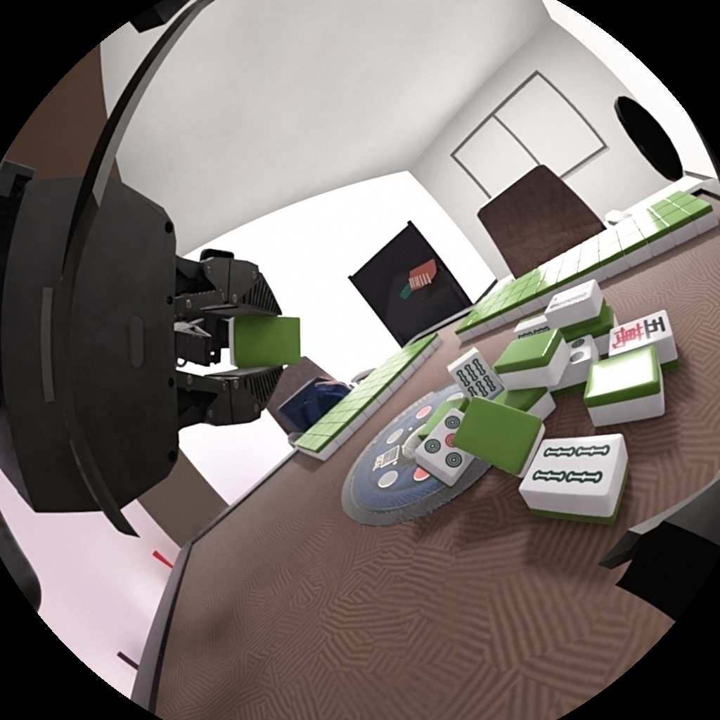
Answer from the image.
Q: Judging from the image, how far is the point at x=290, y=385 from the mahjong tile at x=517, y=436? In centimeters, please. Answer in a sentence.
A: As the crow flies, the point at x=290, y=385 to the mahjong tile at x=517, y=436 is 165.0 centimeters.
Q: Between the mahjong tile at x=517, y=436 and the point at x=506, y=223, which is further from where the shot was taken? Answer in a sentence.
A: Seen from the camera, of the point at x=506, y=223 and the mahjong tile at x=517, y=436 the further one is the point at x=506, y=223.
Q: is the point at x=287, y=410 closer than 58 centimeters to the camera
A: no
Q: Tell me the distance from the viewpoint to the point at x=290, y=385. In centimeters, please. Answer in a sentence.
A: The point at x=290, y=385 sits 170.4 centimeters from the camera.
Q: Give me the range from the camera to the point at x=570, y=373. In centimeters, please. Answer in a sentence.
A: Along the camera's viewing axis, the point at x=570, y=373 is 16.5 centimeters out.
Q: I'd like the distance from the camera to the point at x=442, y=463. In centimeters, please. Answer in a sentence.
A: The point at x=442, y=463 is at a depth of 18.2 centimeters.
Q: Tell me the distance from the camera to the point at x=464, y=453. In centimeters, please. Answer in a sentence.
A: The point at x=464, y=453 is at a depth of 18.3 centimeters.
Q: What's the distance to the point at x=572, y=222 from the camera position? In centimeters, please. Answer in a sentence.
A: The distance from the camera to the point at x=572, y=222 is 83.8 centimeters.
